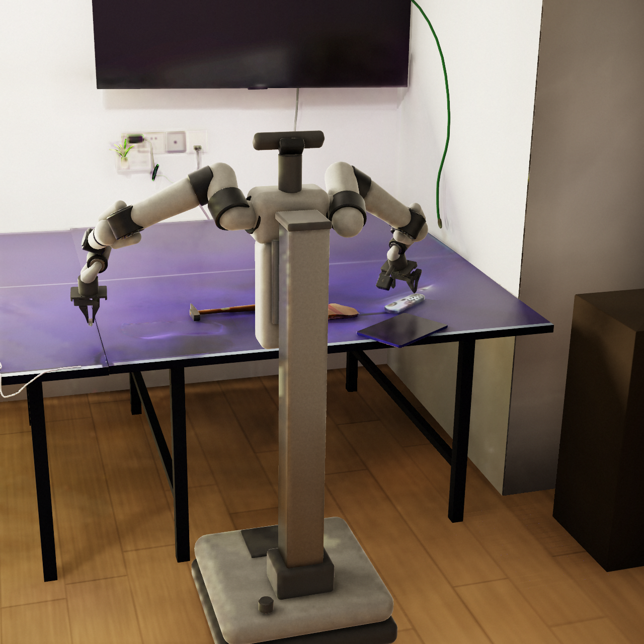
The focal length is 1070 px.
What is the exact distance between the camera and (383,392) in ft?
15.35

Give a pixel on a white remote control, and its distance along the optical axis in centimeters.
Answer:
(399, 303), 343.5 centimeters

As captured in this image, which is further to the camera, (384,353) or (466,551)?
(384,353)

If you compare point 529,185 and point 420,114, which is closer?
point 529,185

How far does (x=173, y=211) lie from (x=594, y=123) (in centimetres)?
150.0

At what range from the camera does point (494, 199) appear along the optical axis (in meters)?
3.69

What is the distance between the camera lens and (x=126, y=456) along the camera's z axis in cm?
407.2

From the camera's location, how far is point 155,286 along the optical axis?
3622 mm

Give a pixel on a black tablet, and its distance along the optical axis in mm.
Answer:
(409, 332), 3202 mm

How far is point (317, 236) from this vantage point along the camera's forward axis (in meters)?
2.55

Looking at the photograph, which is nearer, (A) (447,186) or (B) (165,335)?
(B) (165,335)

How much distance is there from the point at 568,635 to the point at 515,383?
0.93 m

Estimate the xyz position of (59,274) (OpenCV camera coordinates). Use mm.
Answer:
(-915, -166, 3728)

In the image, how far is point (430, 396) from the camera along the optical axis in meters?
4.46

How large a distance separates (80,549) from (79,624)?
0.40m

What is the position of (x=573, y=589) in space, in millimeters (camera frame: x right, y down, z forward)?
(772, 821, 3277)

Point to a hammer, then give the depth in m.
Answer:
(194, 312), 3.310 m

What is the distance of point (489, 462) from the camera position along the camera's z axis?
391.0 centimetres

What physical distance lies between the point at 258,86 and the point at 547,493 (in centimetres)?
192.7

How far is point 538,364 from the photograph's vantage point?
145.03 inches
